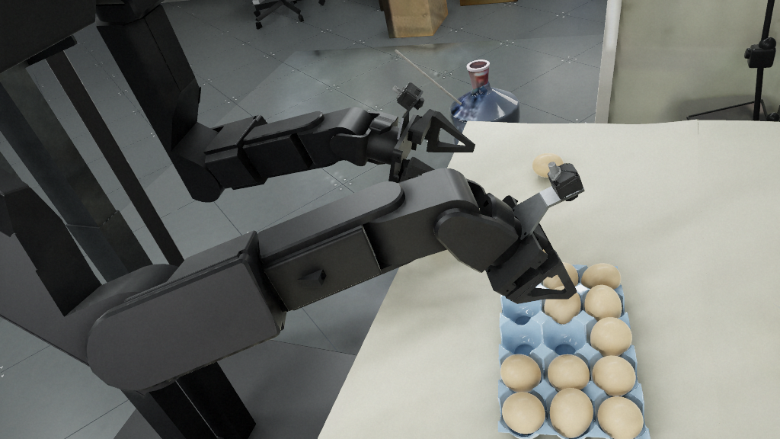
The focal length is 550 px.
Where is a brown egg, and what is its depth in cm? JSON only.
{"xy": [517, 409], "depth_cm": 54.7}
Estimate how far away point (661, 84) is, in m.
1.547
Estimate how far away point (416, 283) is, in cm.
78.4
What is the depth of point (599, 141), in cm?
97.0
